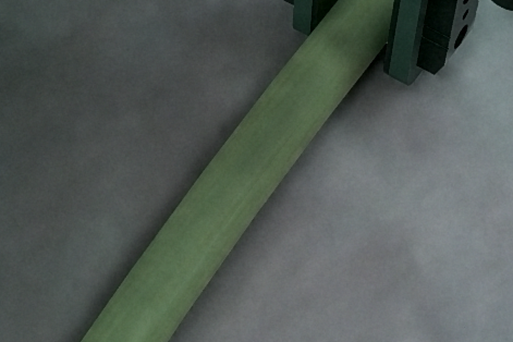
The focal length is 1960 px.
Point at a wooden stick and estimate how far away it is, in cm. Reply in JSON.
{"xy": [310, 76], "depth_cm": 45.5}
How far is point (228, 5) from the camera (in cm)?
48.8
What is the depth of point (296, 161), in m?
0.46
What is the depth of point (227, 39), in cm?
48.1
